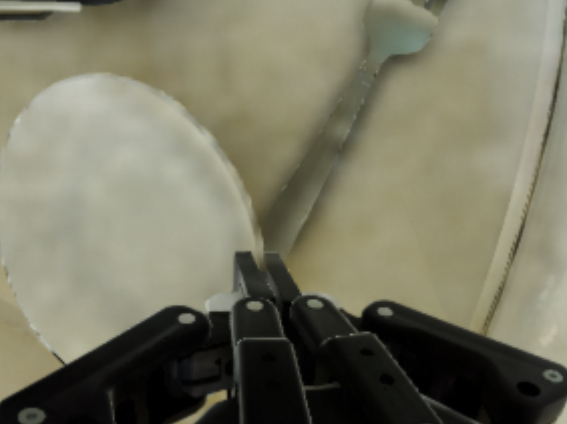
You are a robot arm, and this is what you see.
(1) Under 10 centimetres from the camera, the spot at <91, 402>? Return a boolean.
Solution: true
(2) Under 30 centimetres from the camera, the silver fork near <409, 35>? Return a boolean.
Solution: true
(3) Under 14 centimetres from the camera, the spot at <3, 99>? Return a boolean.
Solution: false
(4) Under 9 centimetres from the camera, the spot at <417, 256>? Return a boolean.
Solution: false
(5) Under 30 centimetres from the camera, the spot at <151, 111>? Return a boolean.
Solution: true
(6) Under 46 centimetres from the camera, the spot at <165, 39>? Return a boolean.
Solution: true
